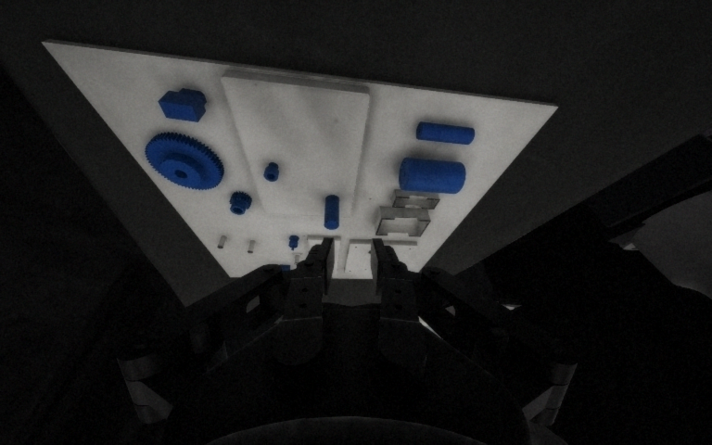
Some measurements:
Q: tool tip to the large blue gear at (174, 159), distance please
A: ~18.3 cm
Q: Would the tool's pointing direction hit within 5 cm of the thin blue rod at (435, 134)? Return a boolean.
A: false
Q: Estimate how much forward motion is left before the fingertips come level with the large blue cylinder at (429, 177).
A: ~7.7 cm
Q: How far ahead, along the approach direction, is the blue block at (194, 101) from the gripper fingers?
A: ~3.9 cm
Q: Robot hand: nearer to the blue peg at (334, 199) or to the point at (146, 107)?
A: the blue peg at (334, 199)
Q: How big is the gap between the gripper tips and the point at (79, 63)?
A: ~23.2 cm
